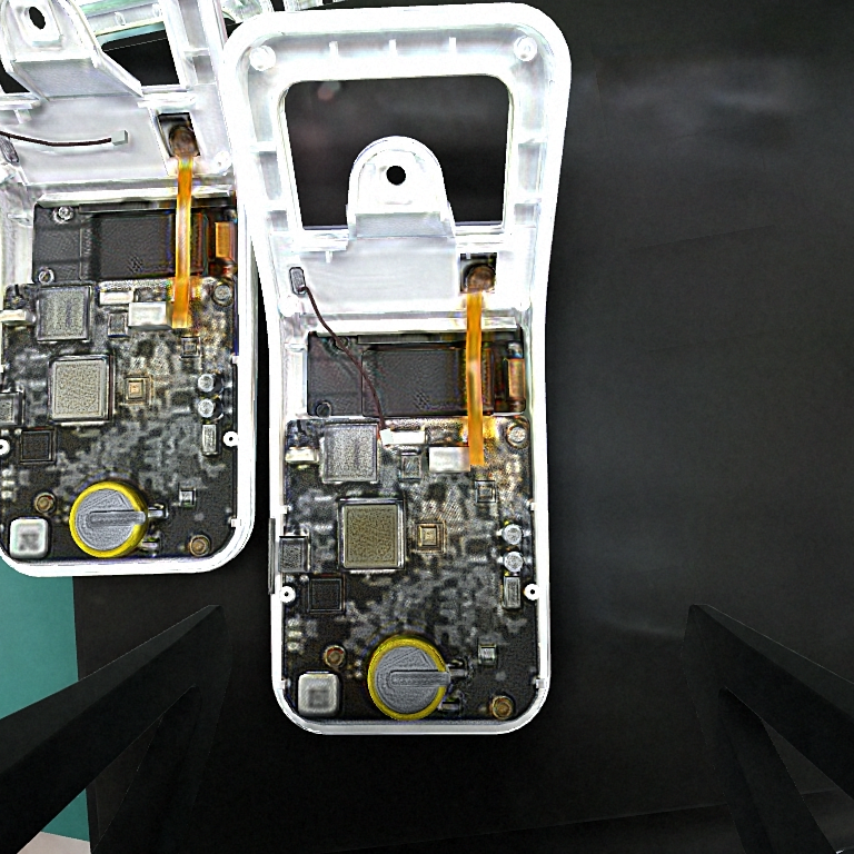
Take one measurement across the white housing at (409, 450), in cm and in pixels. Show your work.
True span: about 17.0 cm
Edges: (392, 6), (421, 734)
Span in the image = sqrt((421 - 392)^2 + (734 - 6)^2) = 729 px
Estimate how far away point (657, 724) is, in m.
0.15
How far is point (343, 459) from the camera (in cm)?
15.5
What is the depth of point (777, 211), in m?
0.17
